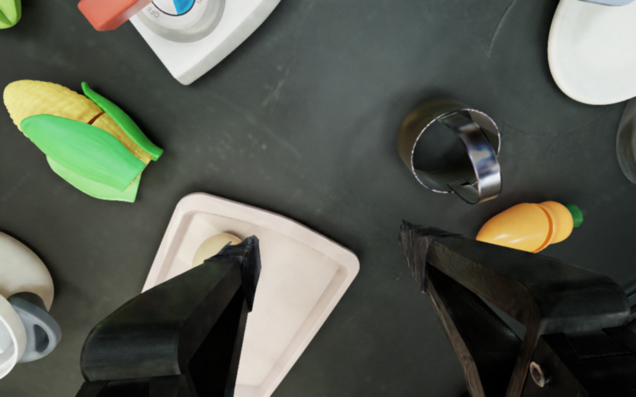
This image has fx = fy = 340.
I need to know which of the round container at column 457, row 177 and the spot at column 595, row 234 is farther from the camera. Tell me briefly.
My answer is the spot at column 595, row 234.

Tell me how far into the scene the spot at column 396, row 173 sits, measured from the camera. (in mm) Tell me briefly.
About 253 mm.

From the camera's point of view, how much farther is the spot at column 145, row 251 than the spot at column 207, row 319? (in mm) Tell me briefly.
Estimated 183 mm.

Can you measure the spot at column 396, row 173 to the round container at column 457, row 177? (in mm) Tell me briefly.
Around 42 mm.

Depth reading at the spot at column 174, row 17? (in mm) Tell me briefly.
About 165 mm.

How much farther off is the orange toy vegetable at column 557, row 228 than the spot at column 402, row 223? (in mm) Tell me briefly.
106 mm, approximately.

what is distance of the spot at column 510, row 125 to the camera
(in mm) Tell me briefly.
The depth is 242 mm.

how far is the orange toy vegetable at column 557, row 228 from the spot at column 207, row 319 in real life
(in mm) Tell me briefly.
Close to 259 mm.

